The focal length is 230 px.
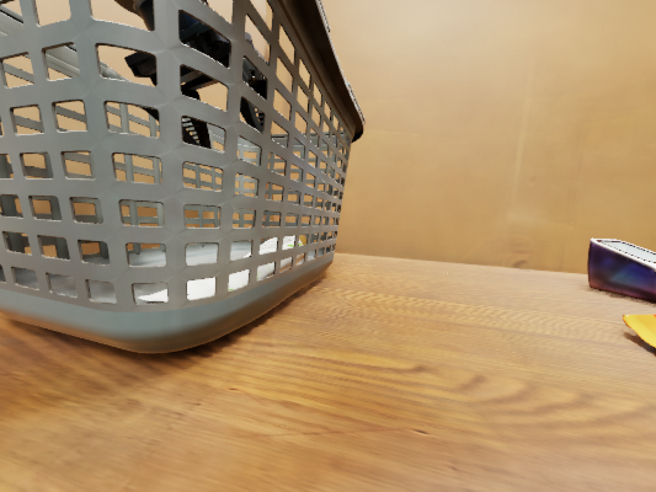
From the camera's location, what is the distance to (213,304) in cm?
15.7

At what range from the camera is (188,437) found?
108 millimetres

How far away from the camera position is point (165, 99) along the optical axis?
0.118 m

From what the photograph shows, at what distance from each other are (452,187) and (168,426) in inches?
27.81

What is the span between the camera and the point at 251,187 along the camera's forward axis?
2.312 feet

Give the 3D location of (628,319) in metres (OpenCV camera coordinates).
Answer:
(0.311, 0.075, 0.227)

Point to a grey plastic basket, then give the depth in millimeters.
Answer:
(43, 298), 153 millimeters

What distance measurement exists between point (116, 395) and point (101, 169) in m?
0.120

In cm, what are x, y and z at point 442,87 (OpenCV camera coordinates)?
(30.8, -42.2, 60.6)

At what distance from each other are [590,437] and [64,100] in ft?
1.002

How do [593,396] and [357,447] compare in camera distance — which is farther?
[593,396]

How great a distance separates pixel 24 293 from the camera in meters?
0.159

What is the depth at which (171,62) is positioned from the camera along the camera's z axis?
0.116 m

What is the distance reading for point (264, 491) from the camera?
0.087m

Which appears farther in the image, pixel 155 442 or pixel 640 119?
pixel 640 119

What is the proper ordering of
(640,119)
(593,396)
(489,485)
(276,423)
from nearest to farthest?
(489,485)
(276,423)
(593,396)
(640,119)

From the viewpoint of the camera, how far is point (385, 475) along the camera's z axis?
0.304 ft

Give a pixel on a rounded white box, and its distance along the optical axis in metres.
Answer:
(625, 274), 0.359 metres

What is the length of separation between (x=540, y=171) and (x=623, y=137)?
17.6 cm
